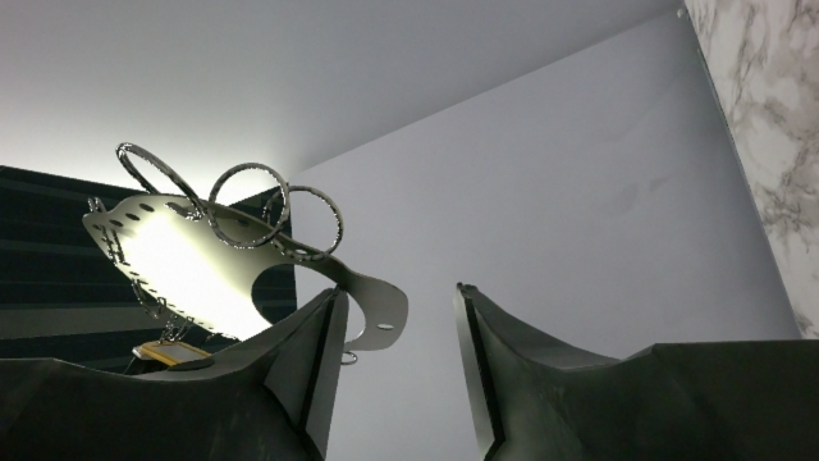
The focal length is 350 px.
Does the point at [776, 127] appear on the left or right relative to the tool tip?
Pretty sure it's right.
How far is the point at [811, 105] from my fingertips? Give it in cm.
About 39.0 cm from the point at [811, 105].
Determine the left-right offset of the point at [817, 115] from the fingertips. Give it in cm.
It's 34.0 cm to the right.
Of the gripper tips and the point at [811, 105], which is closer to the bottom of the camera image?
The gripper tips are closer to the bottom edge than the point at [811, 105].
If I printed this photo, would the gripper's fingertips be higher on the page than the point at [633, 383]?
Yes.
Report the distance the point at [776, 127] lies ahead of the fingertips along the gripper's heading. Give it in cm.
23.3 cm in the pointing direction.
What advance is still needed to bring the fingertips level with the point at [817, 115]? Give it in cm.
Close to 18.2 cm.
